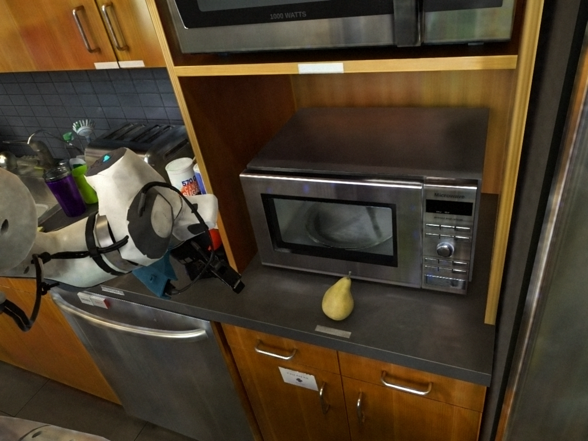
Determine whether the silver microwave at pixel column 412, row 179 or the purple tumbler at pixel column 67, row 186 is closer to the camera.
The silver microwave.
How much distance separates the camera from point column 329, row 148?
Approx. 99.2 centimeters.
How far into the scene is the cabinet door at pixel column 14, row 349, counting from the camera?
Approx. 186.4 centimeters.
Estimate, in the real 3D scene, the distance from the silver microwave at pixel column 412, row 179 to the purple tumbler at pixel column 67, row 186.
Approx. 111.5 centimeters.
Does point column 154, row 59 sit beyond the 70 centimeters mark from the camera? (yes/no)
Yes.
Point column 427, row 409 or point column 517, row 39: which one is nearer the camera?
Point column 517, row 39.
Is point column 461, row 82 set back farther from the camera than point column 546, row 369? (yes/no)
Yes.
